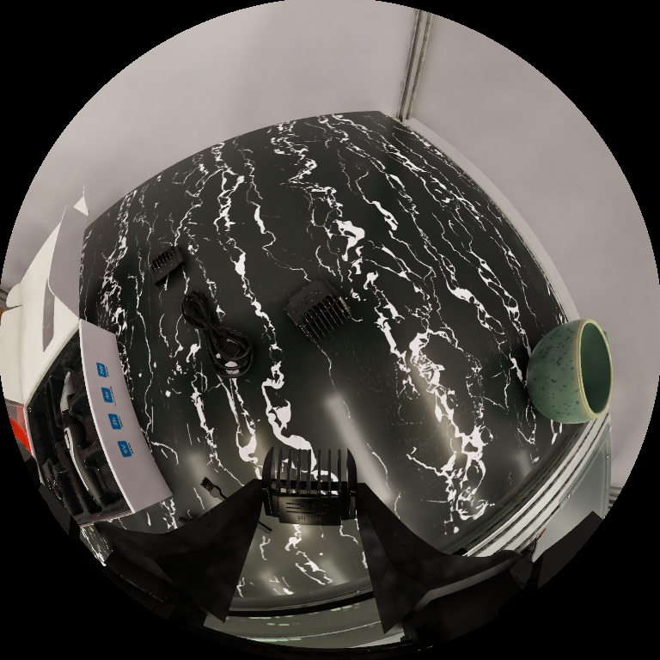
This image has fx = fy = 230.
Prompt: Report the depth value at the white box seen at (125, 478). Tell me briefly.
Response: 114 mm.

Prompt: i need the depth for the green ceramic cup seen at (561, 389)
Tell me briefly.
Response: About 125 mm.

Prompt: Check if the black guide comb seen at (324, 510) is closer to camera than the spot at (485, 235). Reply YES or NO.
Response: YES

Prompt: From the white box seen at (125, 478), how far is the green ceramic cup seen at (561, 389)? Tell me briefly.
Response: It's about 396 mm.

